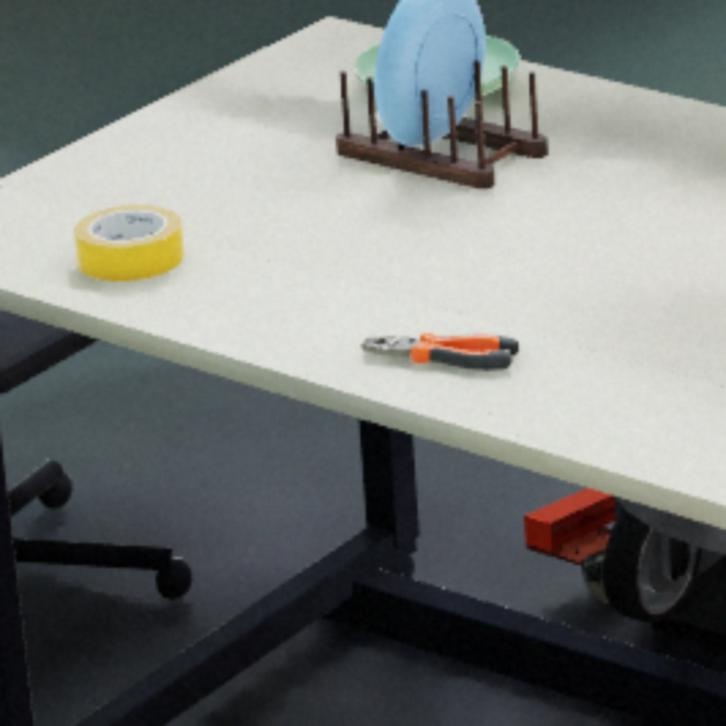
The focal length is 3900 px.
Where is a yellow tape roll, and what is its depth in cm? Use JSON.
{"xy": [132, 233], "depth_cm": 415.4}
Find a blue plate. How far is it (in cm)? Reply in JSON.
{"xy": [448, 42], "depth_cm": 430.6}
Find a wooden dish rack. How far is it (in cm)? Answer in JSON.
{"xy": [525, 140], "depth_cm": 433.8}
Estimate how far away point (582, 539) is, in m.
4.921
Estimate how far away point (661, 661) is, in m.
4.675
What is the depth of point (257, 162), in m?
4.359
